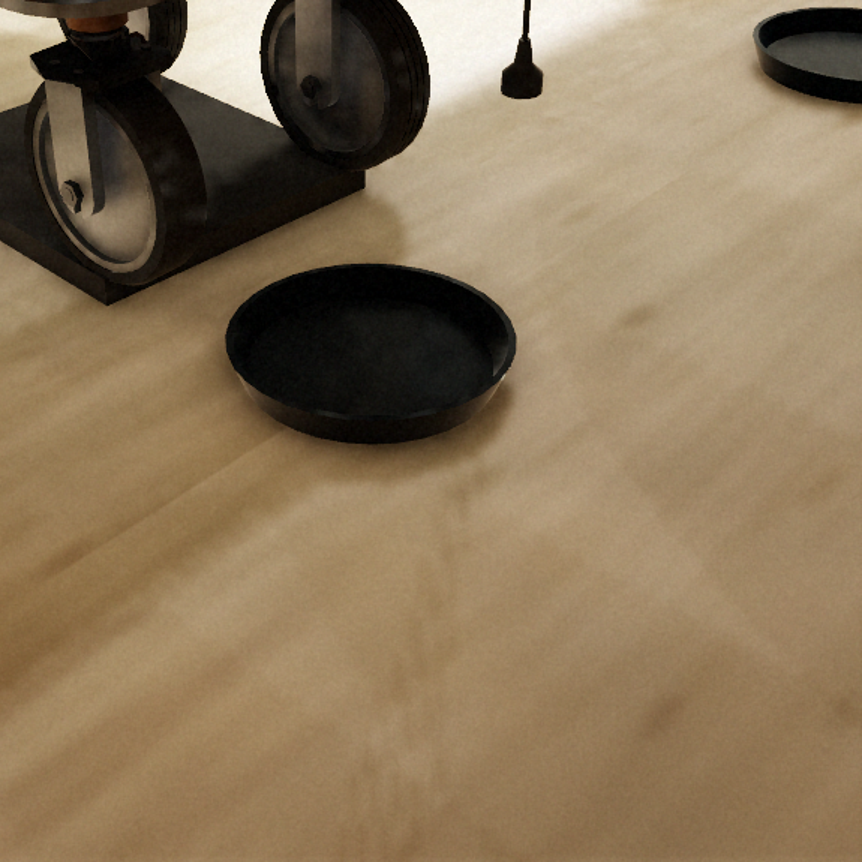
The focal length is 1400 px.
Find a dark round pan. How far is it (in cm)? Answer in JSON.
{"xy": [432, 369], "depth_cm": 107.8}
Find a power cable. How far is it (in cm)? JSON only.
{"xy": [528, 74], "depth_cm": 112.0}
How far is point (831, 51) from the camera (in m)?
1.582
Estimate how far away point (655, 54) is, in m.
1.600
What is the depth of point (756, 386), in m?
1.063
